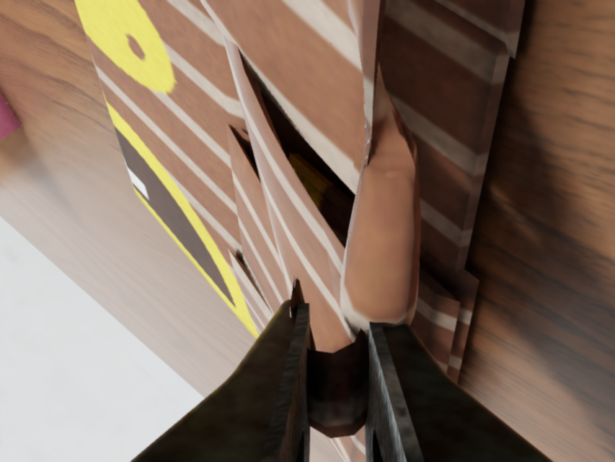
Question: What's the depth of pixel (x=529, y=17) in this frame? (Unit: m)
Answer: roughly 0.133 m

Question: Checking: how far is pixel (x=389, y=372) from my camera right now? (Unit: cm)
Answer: roughly 10.5 cm

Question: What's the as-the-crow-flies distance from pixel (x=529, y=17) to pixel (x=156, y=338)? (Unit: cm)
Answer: roughly 52.8 cm

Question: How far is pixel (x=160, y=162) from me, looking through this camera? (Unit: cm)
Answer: roughly 30.4 cm

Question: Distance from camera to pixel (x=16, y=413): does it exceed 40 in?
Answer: no

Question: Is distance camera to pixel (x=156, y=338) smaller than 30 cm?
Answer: no

